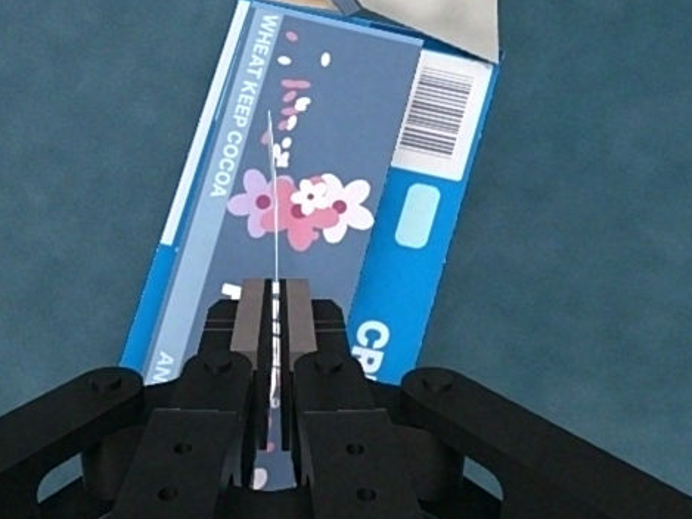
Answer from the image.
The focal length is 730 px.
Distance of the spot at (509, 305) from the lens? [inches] About 12.2 in
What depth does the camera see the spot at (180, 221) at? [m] About 0.244 m
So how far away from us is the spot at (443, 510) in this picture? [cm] About 12.3 cm
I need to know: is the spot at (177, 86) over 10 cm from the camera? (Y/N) Y
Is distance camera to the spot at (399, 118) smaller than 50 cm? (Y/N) Y
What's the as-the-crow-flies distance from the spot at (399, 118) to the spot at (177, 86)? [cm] About 13.4 cm
